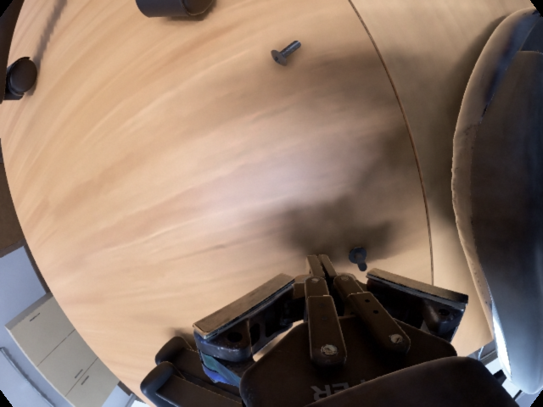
Judging by eye, the spot at pixel (x=165, y=225) is 18.5 cm from the camera.
From the viewpoint of this photo, the black screw @ (x=360, y=254) is 16.2 cm away.
The spot at pixel (x=239, y=28) appears at a camera distance of 13.5 cm.
Relative to the camera, the spot at pixel (x=81, y=67) sits at a depth of 15.5 cm.
In terms of distance to the camera, between the spot at pixel (x=288, y=374) and the spot at pixel (x=348, y=9) the larger belongs to the spot at pixel (x=348, y=9).
The distance from the black screw @ (x=360, y=254) to the spot at pixel (x=165, y=225) is 16.5 cm.
In camera coordinates, the spot at pixel (x=275, y=30) has a depth of 13.3 cm.
